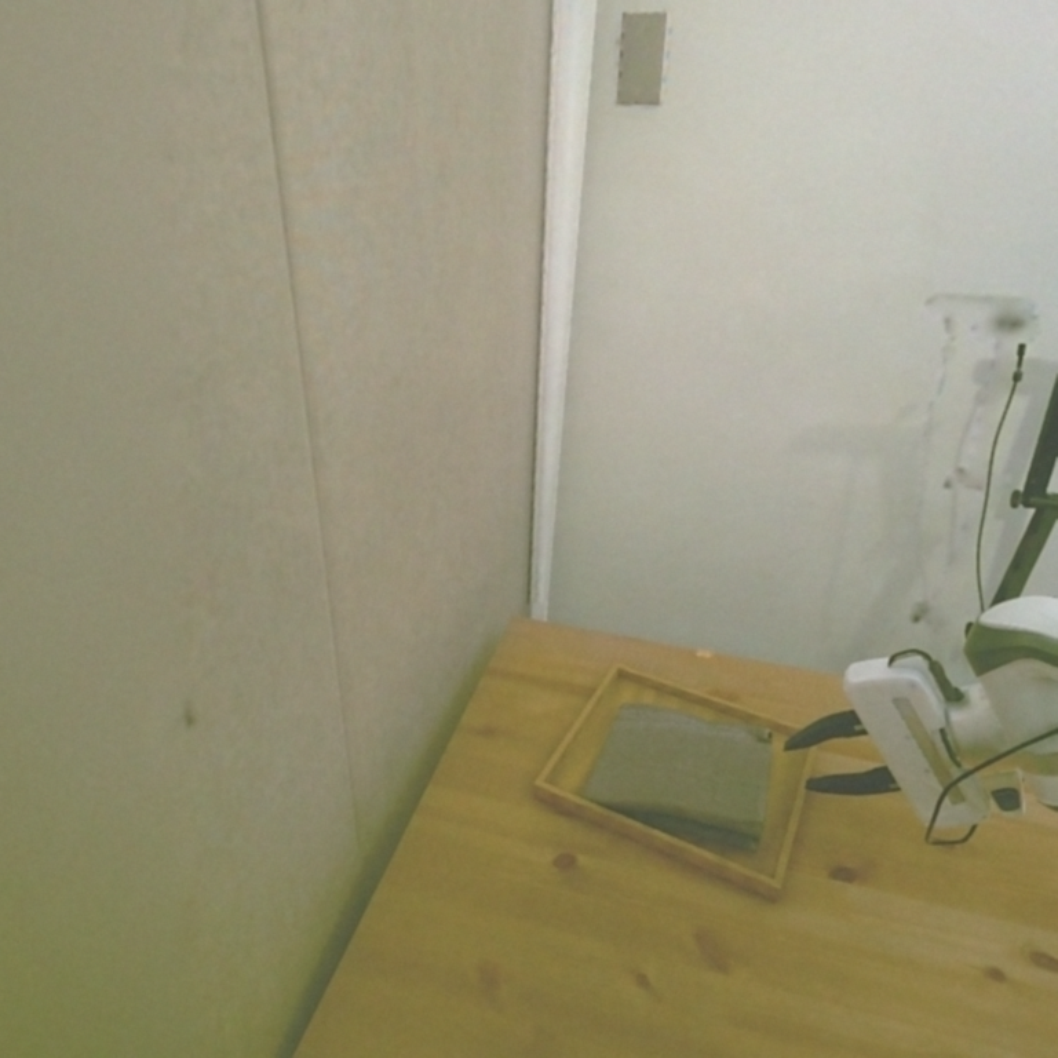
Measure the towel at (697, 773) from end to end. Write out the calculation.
True size ~ 20.5 cm
Edge pixels: (602, 748), (768, 792)
Apparent size = sqrt((768 - 602)**2 + (792 - 748)**2) = 172 px
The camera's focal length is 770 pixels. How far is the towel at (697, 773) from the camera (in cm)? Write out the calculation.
Distance = focal length * true size / apparent size = 770 * 20.5 / 172 = 91.8 cm
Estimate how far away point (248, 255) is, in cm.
50.5
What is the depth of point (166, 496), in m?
0.445
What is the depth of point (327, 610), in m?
0.706
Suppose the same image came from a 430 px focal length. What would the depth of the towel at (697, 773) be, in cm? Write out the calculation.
Distance = focal length * true size / apparent size = 430 * 20.5 / 172 = 51.2 cm
